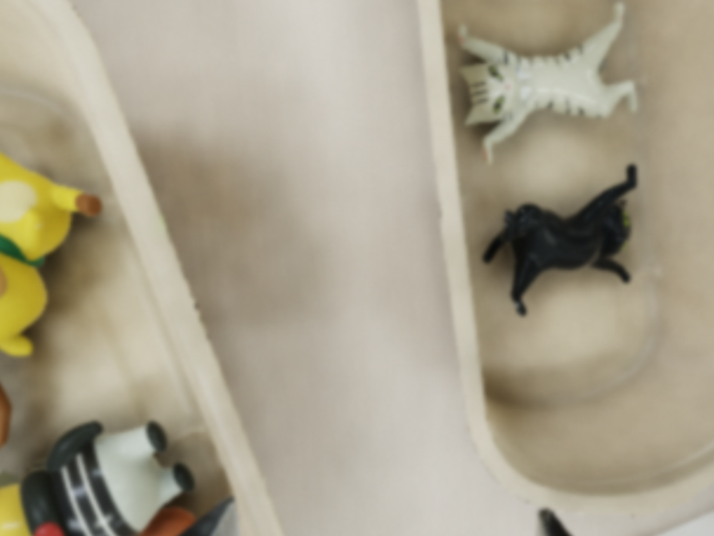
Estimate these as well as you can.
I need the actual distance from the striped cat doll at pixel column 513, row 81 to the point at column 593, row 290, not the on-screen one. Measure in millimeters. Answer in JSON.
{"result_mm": 80}
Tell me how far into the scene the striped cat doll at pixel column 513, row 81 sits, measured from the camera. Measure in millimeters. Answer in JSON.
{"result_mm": 160}
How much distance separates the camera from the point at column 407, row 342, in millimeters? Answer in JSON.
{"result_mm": 178}
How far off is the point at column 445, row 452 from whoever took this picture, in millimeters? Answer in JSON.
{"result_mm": 181}
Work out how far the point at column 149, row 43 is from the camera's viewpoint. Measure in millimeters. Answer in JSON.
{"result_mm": 165}
